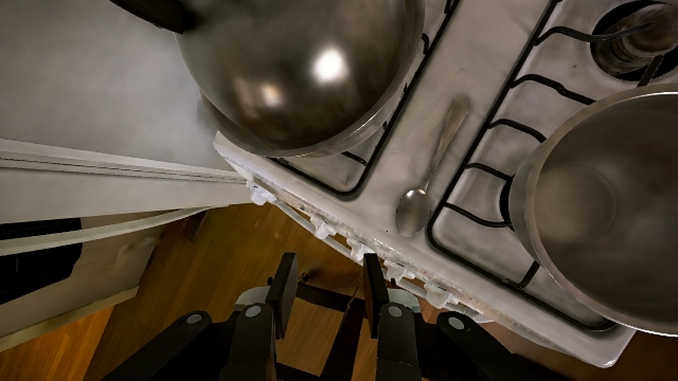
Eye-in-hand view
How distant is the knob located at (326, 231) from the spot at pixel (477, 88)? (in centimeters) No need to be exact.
29 centimeters

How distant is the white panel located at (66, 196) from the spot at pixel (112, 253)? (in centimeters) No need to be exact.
136 centimeters

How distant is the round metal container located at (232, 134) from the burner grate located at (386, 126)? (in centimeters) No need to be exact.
19 centimeters

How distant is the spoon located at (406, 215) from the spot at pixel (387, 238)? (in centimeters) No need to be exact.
4 centimeters

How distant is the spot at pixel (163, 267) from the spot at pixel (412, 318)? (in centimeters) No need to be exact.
192 centimeters

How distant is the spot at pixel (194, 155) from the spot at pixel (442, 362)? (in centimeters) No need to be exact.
53 centimeters

